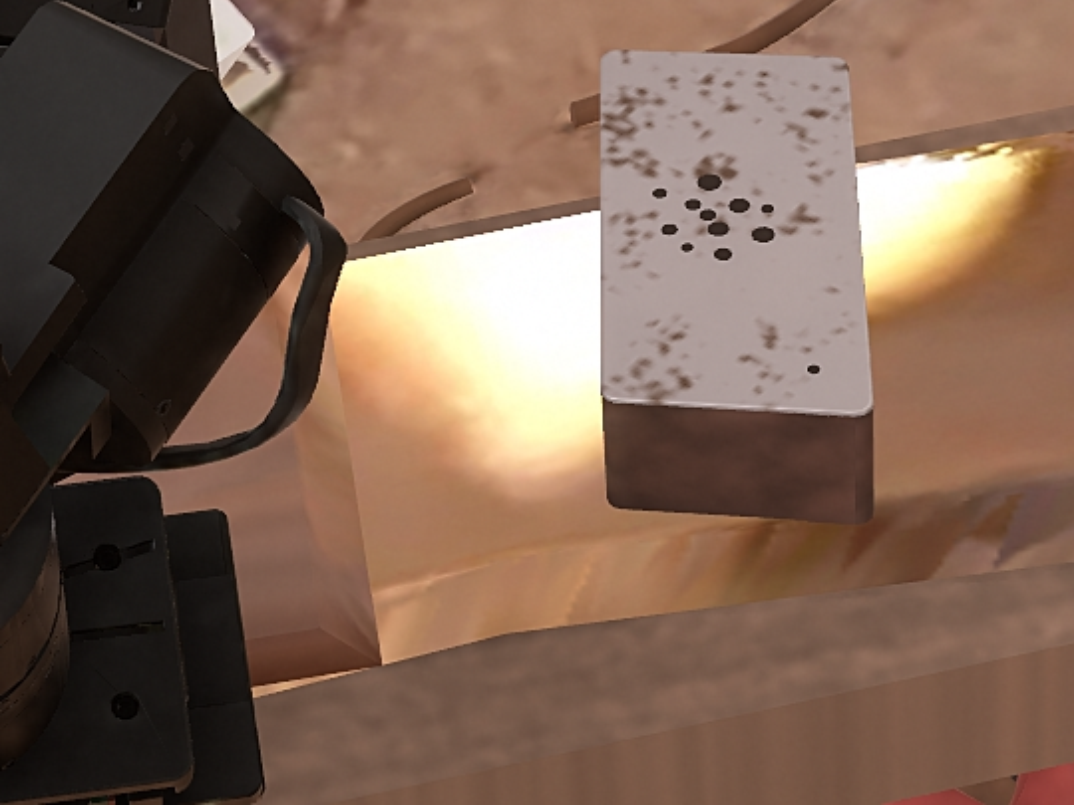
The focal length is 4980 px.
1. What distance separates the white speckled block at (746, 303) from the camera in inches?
~45.1 in
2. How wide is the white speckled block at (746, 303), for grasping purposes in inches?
~2.4 in
